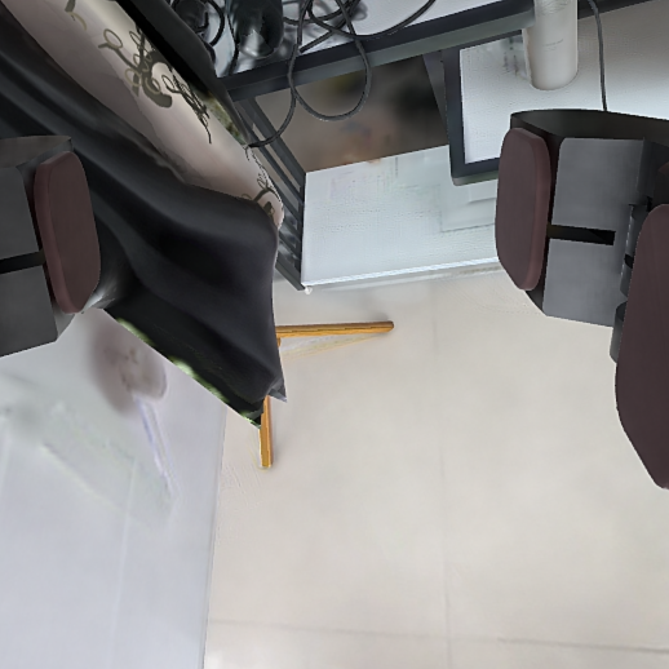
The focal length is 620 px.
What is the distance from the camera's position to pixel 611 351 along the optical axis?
0.107m

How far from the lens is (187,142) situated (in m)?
0.668

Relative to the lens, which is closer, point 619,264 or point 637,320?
point 637,320

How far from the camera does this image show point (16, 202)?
10.4 cm

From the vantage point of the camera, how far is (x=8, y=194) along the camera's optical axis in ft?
0.338

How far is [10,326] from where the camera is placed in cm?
11.0

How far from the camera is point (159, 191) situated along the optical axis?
64.1 centimetres

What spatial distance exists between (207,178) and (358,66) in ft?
0.857

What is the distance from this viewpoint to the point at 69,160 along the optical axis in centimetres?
12.4

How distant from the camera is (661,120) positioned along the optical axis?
120 mm

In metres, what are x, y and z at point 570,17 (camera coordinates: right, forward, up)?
(0.338, 0.898, 0.456)

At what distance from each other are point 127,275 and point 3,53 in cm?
22.8

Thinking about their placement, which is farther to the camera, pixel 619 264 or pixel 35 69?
pixel 35 69

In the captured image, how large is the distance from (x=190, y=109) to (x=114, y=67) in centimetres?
10.2

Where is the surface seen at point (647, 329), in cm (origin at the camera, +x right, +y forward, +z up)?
(3.6, 7.4, 0.1)

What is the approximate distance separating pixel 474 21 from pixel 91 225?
2.385ft

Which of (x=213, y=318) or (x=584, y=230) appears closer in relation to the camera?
(x=584, y=230)
